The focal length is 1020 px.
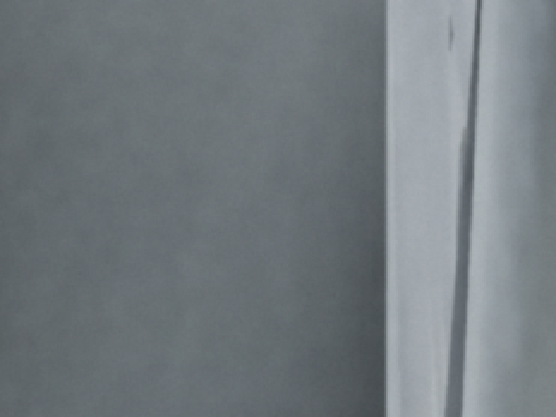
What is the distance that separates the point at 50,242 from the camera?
267mm

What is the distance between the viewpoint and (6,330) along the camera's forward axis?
9.45 inches

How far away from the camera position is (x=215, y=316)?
239 mm

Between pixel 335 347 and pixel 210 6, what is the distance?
7.60 inches

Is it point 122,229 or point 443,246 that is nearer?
point 443,246

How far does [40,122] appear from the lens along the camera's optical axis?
0.32m

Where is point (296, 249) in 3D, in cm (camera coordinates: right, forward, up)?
(0.5, 25.8, -1.0)

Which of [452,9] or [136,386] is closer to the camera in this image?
[452,9]

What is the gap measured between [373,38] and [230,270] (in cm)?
13.2

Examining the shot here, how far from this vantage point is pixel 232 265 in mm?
254

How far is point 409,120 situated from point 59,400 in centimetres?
12.2

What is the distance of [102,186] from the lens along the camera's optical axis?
288 millimetres

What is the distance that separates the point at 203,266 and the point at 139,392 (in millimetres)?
44

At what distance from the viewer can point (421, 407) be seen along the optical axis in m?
0.09

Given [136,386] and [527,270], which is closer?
[527,270]

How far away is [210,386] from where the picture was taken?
0.722ft

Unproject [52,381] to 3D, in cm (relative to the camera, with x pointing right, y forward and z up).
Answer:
(-5.0, 22.5, -3.8)

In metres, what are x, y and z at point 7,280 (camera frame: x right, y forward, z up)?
(-0.067, 0.255, -0.018)

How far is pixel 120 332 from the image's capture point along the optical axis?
237 mm

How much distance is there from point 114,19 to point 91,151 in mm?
92

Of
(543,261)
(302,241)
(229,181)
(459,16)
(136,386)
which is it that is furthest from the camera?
(229,181)

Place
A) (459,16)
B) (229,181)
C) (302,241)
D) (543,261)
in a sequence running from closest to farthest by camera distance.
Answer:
(543,261) < (459,16) < (302,241) < (229,181)

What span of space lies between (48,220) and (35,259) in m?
0.02
